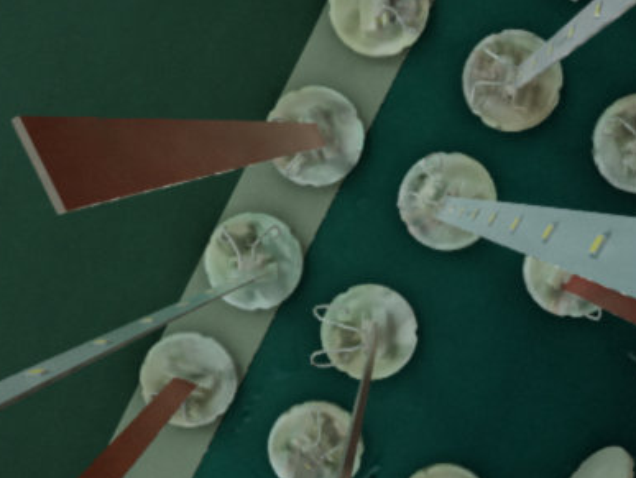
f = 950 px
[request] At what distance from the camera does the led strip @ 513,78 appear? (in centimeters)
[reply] 37.2 cm
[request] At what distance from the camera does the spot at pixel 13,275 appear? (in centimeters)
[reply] 41.4 cm
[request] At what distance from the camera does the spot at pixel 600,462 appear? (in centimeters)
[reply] 37.8 cm
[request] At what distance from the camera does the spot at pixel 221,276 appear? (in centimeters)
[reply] 39.3 cm
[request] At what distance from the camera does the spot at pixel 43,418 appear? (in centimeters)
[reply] 41.7 cm
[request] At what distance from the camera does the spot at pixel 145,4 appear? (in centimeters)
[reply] 40.1 cm
